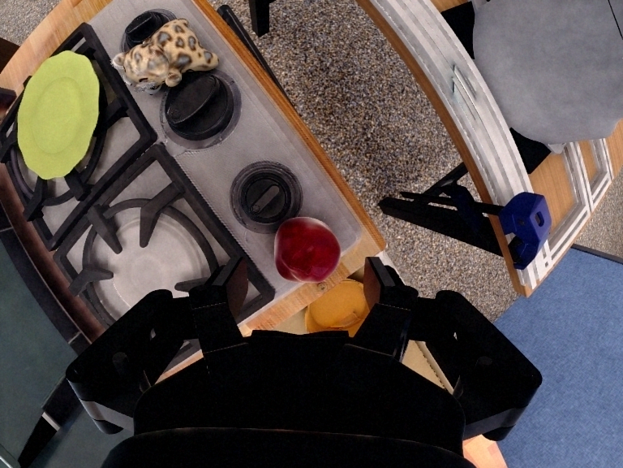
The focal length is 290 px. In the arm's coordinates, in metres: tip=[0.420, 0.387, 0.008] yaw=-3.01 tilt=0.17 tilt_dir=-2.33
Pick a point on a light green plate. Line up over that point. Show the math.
Light green plate: at (61, 112)
Where the gripper would land: (304, 271)
Gap right in the image ~ -0.170 m
Gap up in the image ~ 0.109 m
Image right, in the arm's axes = (cos(yaw), sin(yaw)) = (cos(-3.01), sin(-3.01)) = (-0.991, -0.131)
Image up, in the arm's axes = (-sin(yaw), cos(yaw)) = (0.131, -0.991)
Move = gap right * image right + gap up * image up = -0.170 * (-0.991, -0.131) + 0.109 * (0.131, -0.991) = (0.183, -0.086) m
Target = tip + move = (0.420, 0.387) + (0.183, -0.086) = (0.603, 0.301) m
Distance to move = sqrt(0.183**2 + (-0.086)**2) = 0.202 m
Lined up before moving (within 0.02 m)? 0.202 >= 0.02, so no
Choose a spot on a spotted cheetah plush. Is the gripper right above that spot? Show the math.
Spotted cheetah plush: at (149, 68)
Where the gripper would land: (304, 271)
Gap right in the image ~ -0.093 m
Gap up in the image ~ 0.123 m
Image right, in the arm's axes = (cos(yaw), sin(yaw)) = (cos(-3.01), sin(-3.01)) = (-0.991, -0.131)
Image up, in the arm's axes = (-sin(yaw), cos(yaw)) = (0.131, -0.991)
Move = gap right * image right + gap up * image up = -0.093 * (-0.991, -0.131) + 0.123 * (0.131, -0.991) = (0.108, -0.110) m
Target = tip + move = (0.420, 0.387) + (0.108, -0.110) = (0.528, 0.277) m
Distance to move = sqrt(0.108**2 + (-0.110)**2) = 0.154 m
Lined up (within 0.02 m)? 0.154 >= 0.02, so no
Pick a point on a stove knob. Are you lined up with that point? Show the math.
Stove knob: at (200, 96)
Where the gripper would land: (304, 271)
Gap right in the image ~ -0.061 m
Gap up in the image ~ 0.104 m
Image right, in the arm's axes = (cos(yaw), sin(yaw)) = (cos(-3.01), sin(-3.01)) = (-0.991, -0.131)
Image up, in the arm's axes = (-sin(yaw), cos(yaw)) = (0.131, -0.991)
Move = gap right * image right + gap up * image up = -0.061 * (-0.991, -0.131) + 0.104 * (0.131, -0.991) = (0.074, -0.095) m
Target = tip + move = (0.420, 0.387) + (0.074, -0.095) = (0.494, 0.292) m
Distance to move = sqrt(0.074**2 + (-0.095)**2) = 0.120 m
Lined up (within 0.02 m)? 0.120 >= 0.02, so no
